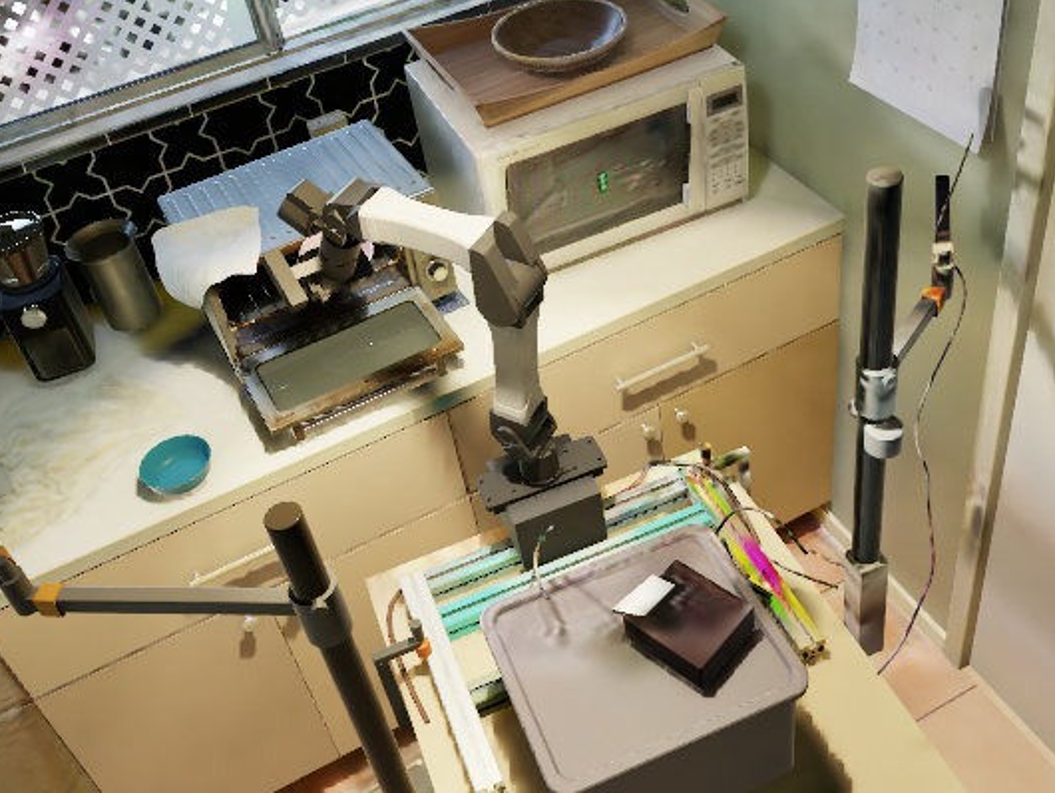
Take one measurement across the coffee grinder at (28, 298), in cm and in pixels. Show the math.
Physical size ≈ 14.3 cm
Edges: (0, 313), (71, 278)
Size in pixels = √((71 − 0)² + (313 − 278)²) = 79 px
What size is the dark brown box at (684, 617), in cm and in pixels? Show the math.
Physical size ≈ 14.2 cm
Edges: (639, 586), (734, 652)
Size in pixels = √((734 − 639)² + (652 − 586)²) = 116 px
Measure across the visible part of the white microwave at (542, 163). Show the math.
Physical size ≈ 61.7 cm
Edges: (428, 170), (748, 153)
Size in pixels = √((748 − 428)² + (170 − 153)²) = 320 px
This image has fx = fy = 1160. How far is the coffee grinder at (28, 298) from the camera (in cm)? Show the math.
Distance from the camera = focal length × physical size ÷ size in pixels = 1160 × 14.3 ÷ 79 = 210.0 cm
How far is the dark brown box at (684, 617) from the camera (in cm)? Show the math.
Distance from the camera = focal length × physical size ÷ size in pixels = 1160 × 14.2 ÷ 116 = 142.0 cm
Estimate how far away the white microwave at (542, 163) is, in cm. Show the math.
Distance from the camera = focal length × physical size ÷ size in pixels = 1160 × 61.7 ÷ 320 = 223.7 cm
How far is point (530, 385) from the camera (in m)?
1.642
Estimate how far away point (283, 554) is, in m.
1.108
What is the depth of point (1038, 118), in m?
1.619
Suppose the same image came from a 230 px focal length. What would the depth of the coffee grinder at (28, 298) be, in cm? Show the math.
Distance from the camera = focal length × physical size ÷ size in pixels = 230 × 14.3 ÷ 79 = 41.6 cm
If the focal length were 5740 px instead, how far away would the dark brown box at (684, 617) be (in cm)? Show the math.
Distance from the camera = focal length × physical size ÷ size in pixels = 5740 × 14.2 ÷ 116 = 702.7 cm
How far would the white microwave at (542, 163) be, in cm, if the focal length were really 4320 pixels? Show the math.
Distance from the camera = focal length × physical size ÷ size in pixels = 4320 × 61.7 ÷ 320 = 833.0 cm
